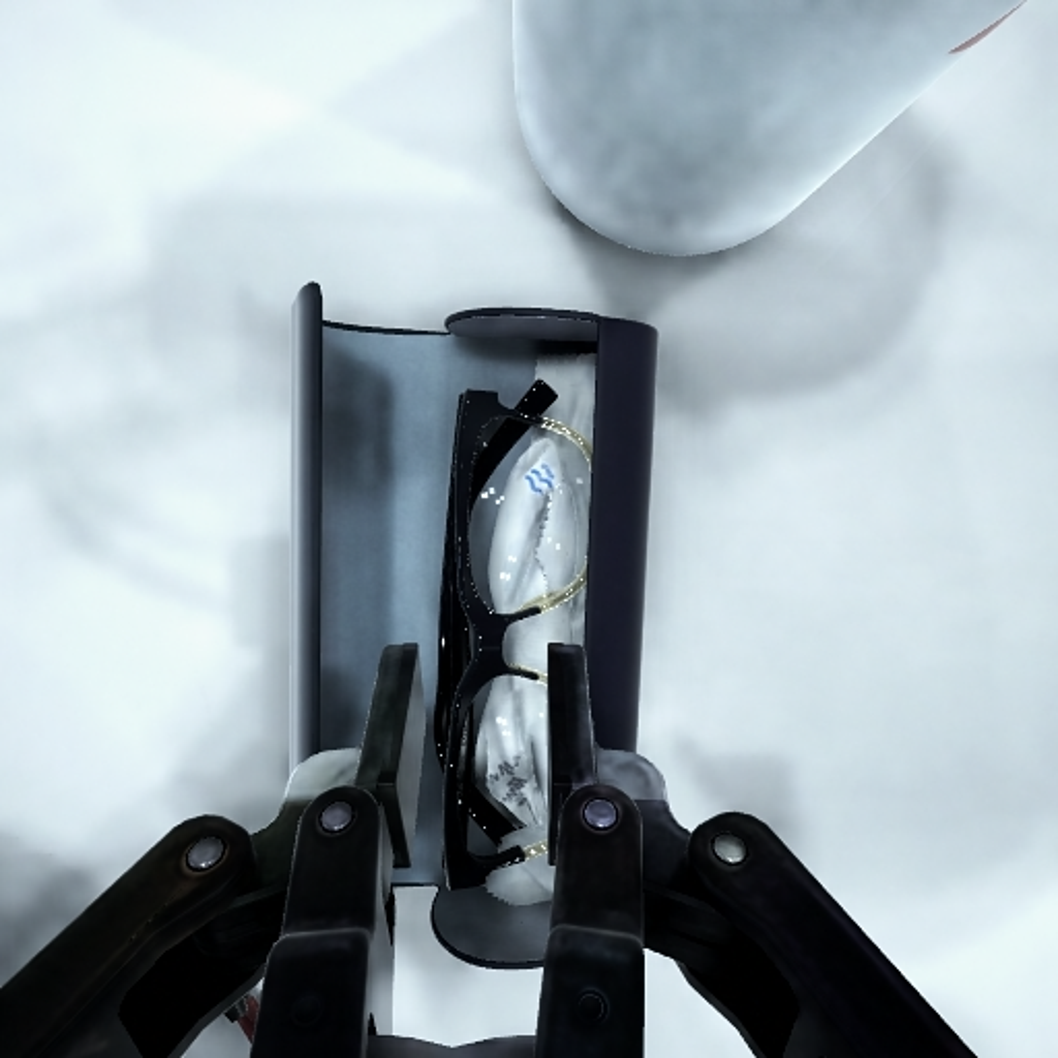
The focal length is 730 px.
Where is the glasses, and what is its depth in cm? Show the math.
Pixel: (494, 515)
Edges: (494, 869), (526, 393)
Apparent span = sqrt((526 - 494)^2 + (869 - 393)^2) = 477 px
Physical span: about 12.9 cm
Distance from the camera = focal length * physical span / apparent span = 730 * 12.9 / 477 = 19.7 cm
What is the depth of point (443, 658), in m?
0.209
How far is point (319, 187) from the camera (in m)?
0.202
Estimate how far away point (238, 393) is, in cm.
20.7
